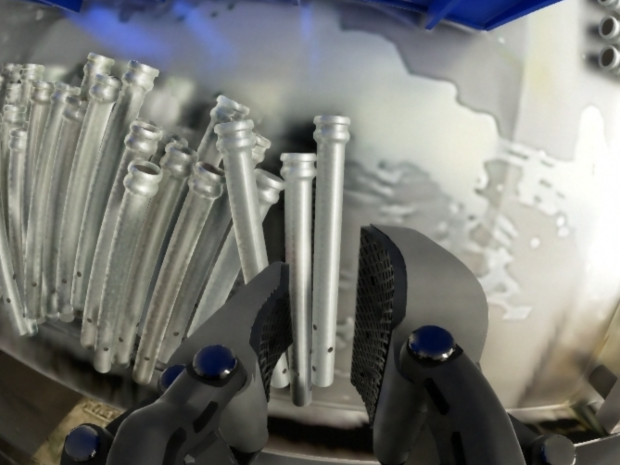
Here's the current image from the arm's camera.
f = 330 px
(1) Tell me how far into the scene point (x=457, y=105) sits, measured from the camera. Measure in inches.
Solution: Somewhere near 5.2 in.
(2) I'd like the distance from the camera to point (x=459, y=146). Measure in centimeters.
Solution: Its depth is about 13.5 cm.
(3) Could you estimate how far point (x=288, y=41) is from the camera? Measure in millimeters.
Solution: It's about 129 mm away.
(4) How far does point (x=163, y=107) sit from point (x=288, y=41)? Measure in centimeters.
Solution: Just about 6.5 cm.
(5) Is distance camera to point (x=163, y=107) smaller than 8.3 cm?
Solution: no
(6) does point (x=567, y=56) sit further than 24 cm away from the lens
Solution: no
